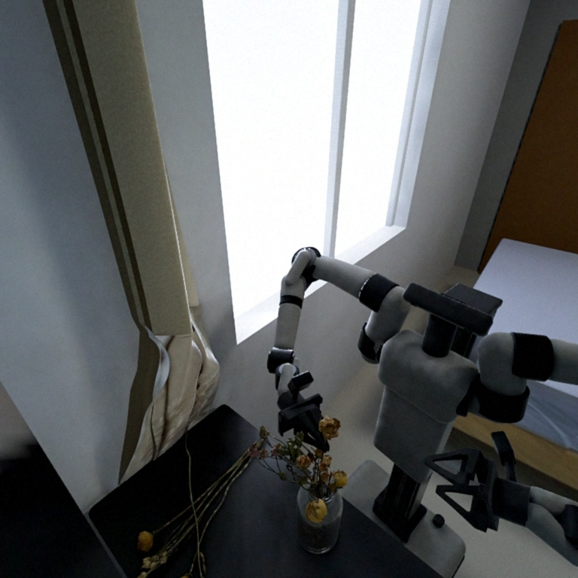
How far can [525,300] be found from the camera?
70.05 inches

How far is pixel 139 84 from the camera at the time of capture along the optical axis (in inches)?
20.46

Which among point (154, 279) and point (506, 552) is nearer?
point (154, 279)

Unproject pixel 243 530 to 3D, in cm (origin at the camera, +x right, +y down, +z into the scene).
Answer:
(-11.0, 58.5, 81.9)

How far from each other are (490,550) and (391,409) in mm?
1101

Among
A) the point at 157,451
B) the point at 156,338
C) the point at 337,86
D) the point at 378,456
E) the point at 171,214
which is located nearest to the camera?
the point at 171,214

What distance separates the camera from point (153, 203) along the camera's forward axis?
1.982 ft

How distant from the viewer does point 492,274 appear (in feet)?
6.633

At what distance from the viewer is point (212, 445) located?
3.313 ft

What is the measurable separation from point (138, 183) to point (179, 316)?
0.280m

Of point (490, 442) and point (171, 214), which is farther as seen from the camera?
point (490, 442)

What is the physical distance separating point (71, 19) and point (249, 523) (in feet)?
3.503

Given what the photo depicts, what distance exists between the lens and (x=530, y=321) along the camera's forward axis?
162.3 cm

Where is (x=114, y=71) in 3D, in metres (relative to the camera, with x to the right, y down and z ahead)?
(-0.257, -0.320, 0.498)

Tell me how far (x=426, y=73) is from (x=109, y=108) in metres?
1.686

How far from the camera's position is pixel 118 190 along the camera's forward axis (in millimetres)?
667

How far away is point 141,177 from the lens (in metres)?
0.577
